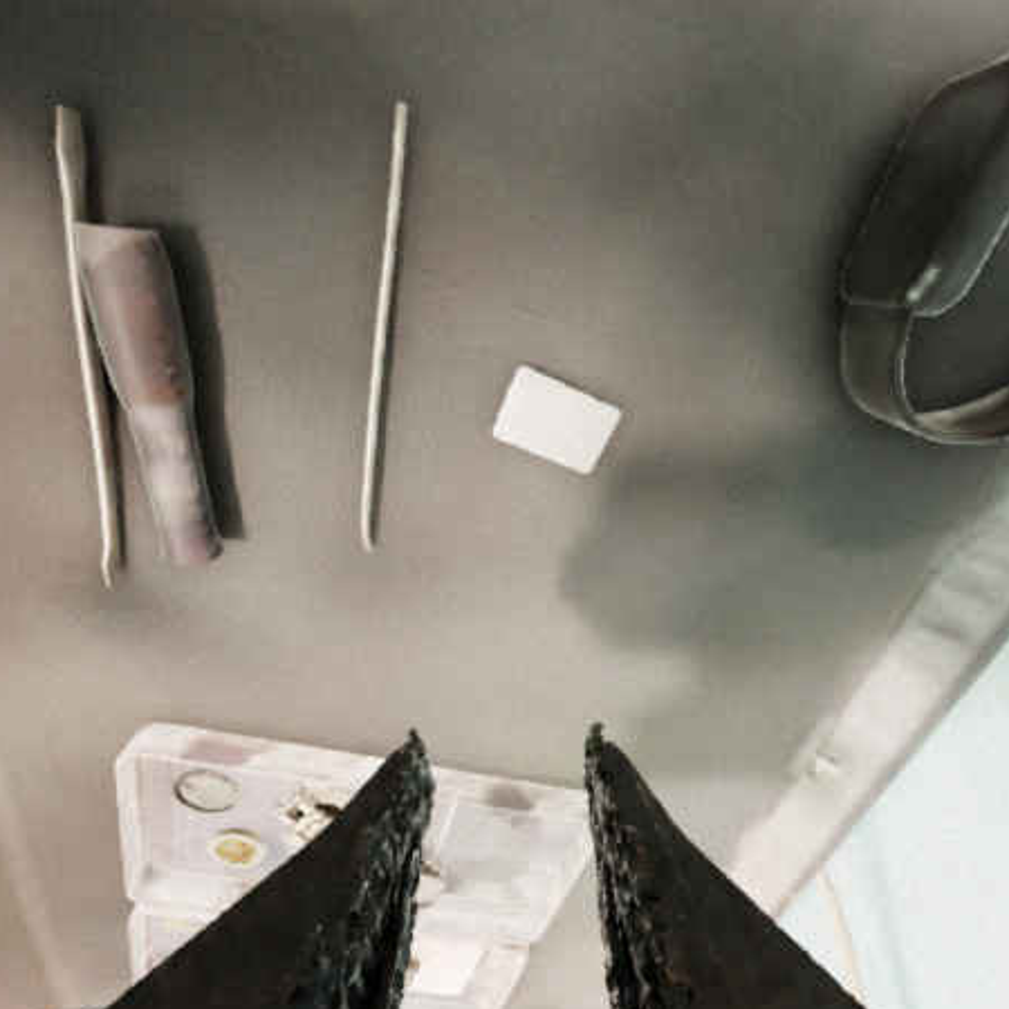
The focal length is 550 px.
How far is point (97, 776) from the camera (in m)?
0.205
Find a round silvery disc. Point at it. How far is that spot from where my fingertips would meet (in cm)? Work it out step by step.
Where the fingertips would meet: at (509, 758), depth ≈ 11.4 cm
Round silvery disc: at (198, 797), depth ≈ 20.9 cm
Ahead = object depth - fingertip depth = 20.9 - 11.4 = 9.5 cm
Right of the fingertips ≈ -12.2 cm
Down from the fingertips ≈ 4.7 cm
Straight-line distance = sqrt(ahead^2 + right^2 + down^2) = sqrt(9.5^2 + (-12.2)^2 + 4.7^2) = 16.2 cm
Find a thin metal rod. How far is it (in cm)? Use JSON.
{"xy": [373, 436], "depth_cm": 14.3}
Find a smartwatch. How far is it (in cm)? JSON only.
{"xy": [951, 184], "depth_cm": 10.5}
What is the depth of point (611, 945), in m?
0.087
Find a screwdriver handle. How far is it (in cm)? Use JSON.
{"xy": [149, 294], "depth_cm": 11.6}
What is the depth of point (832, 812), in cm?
21.4
